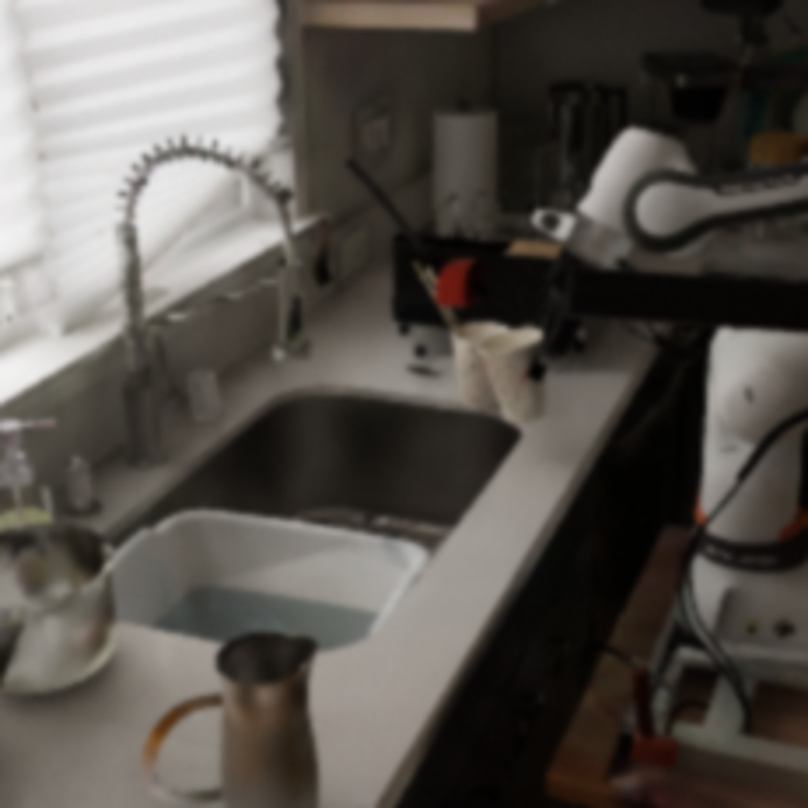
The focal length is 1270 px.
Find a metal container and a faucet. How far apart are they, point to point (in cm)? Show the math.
Metal container: at (267, 771), depth ≈ 102.5 cm
Faucet: at (141, 390), depth ≈ 168.3 cm
Offset across the image ≈ 40.7 cm
Depth offset = 168.3 − 102.5 = 65.8 cm
Straight-line distance = √(offset across the image² + depth offset²) = √(40.7² + 65.8²) = 77.4 cm
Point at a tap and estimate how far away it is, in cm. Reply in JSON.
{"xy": [295, 341], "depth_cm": 160.8}
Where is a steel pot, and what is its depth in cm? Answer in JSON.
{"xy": [12, 624], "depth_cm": 121.6}
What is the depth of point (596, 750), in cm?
144.7
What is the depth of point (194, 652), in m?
1.328
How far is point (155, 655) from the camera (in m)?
1.324
